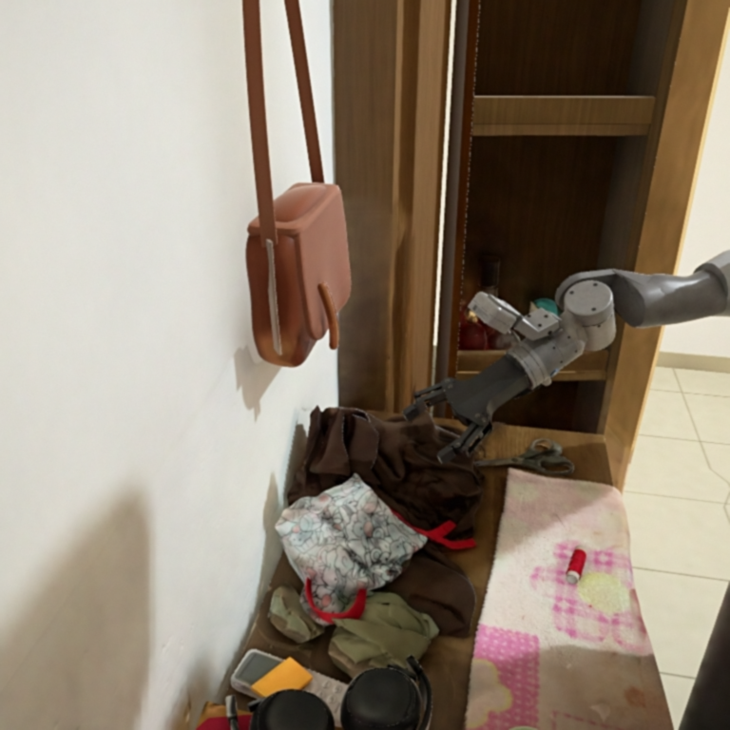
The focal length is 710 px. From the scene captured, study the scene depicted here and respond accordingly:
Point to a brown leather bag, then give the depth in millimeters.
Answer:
[304, 240], 689 millimeters

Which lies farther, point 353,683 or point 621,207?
point 621,207

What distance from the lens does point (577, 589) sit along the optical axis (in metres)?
0.866

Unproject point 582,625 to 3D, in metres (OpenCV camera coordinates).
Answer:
(0.251, 0.302, 0.818)

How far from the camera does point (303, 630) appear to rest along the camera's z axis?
0.790 metres

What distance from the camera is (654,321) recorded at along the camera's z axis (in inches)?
35.31

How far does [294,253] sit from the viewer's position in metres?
0.681

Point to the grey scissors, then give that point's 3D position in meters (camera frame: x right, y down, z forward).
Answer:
[535,462], at (0.261, 0.149, 1.082)

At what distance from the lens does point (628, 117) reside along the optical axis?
1.031 m

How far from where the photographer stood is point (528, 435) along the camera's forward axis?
116.0cm

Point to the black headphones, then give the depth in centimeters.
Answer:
(380, 708), 61.6 centimeters

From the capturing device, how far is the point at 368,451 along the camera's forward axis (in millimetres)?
957

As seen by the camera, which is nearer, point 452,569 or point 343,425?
point 452,569

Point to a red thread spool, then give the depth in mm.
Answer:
(574, 573), 870 mm

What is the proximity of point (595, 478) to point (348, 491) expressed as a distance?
1.340 feet

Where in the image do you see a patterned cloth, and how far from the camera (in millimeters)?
[352,542], 840 millimeters

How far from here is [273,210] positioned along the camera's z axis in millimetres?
662

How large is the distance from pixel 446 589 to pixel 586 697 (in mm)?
183

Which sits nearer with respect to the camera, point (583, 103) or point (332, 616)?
point (332, 616)

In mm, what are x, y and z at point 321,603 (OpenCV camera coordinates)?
(-50, 275, 817)

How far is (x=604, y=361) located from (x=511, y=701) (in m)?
0.662

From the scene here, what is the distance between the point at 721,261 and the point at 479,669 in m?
0.592
